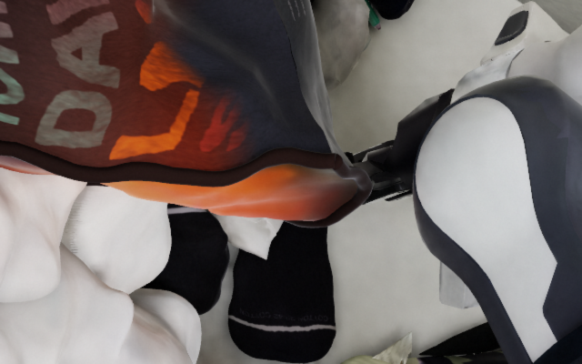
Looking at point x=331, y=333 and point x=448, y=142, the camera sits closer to point x=448, y=142.
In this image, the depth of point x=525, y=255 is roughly 54.0 centimeters.
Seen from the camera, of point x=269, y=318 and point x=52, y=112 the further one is point x=269, y=318.
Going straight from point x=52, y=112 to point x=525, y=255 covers 21.9 centimeters.
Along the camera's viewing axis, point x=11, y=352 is 57.4 centimeters out.
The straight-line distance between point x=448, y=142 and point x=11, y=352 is 23.0 centimeters.
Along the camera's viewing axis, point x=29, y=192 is 60.3 centimeters out.
